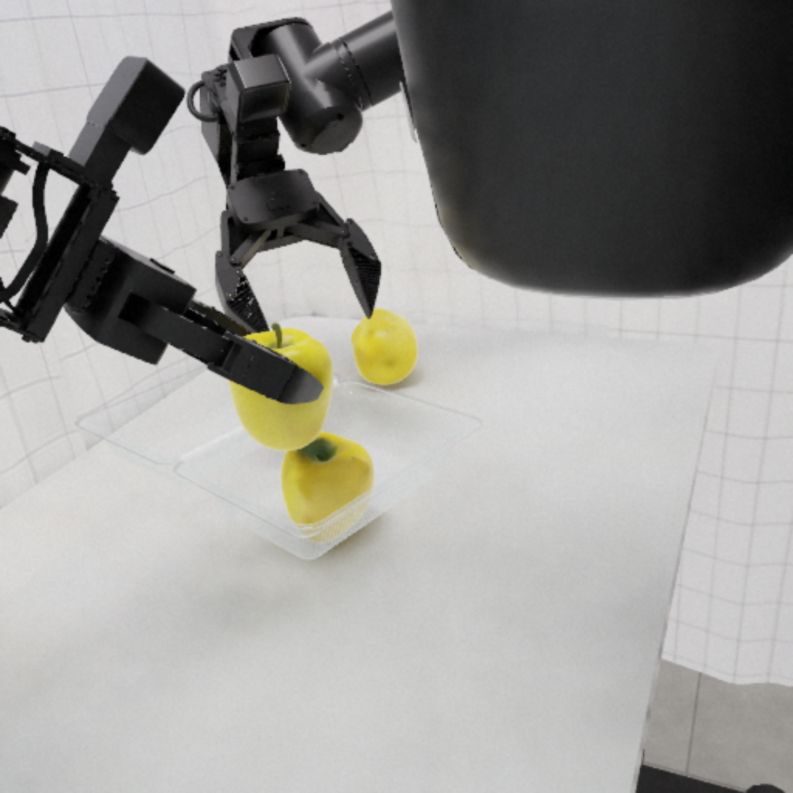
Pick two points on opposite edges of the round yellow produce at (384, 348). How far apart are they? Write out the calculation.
Actual size ≈ 8.6 cm
Opposite edges: (384, 309), (384, 383)
Size in pixels = 383 - 309 = 74 px
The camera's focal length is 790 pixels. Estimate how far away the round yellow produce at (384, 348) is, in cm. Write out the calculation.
Distance = focal length · actual size / size in pixels = 790 · 8.6 / 74 = 91.8 cm
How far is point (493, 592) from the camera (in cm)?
58.3
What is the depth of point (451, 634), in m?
0.549
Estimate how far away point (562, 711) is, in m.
0.480
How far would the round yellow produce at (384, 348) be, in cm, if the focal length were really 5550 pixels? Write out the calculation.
Distance = focal length · actual size / size in pixels = 5550 · 8.6 / 74 = 645.0 cm
